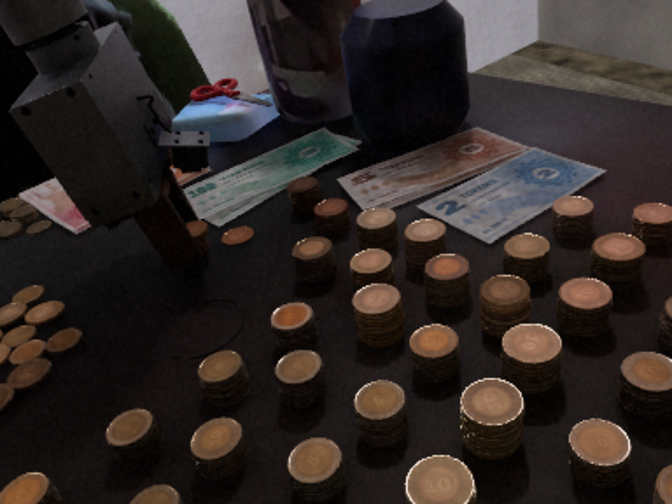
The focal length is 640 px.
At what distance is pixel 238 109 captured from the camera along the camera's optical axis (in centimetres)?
69.5

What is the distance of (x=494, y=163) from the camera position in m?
0.53

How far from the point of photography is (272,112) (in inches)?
27.59

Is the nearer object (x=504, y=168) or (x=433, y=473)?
(x=433, y=473)

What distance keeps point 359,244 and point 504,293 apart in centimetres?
13.4

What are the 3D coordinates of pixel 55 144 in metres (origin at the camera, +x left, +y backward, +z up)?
(0.158, -0.363, 0.061)

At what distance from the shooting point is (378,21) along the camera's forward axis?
527 mm

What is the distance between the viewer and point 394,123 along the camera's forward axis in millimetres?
560

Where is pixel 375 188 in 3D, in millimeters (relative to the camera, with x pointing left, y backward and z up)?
(-33, -527, 53)

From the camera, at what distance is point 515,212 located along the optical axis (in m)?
0.46

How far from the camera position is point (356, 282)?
411 millimetres

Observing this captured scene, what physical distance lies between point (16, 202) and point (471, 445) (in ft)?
1.70

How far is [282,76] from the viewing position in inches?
25.78

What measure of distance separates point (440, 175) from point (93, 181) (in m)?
0.27

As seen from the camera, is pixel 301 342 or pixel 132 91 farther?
pixel 132 91

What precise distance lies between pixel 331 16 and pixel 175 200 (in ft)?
0.85

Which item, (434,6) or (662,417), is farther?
(434,6)
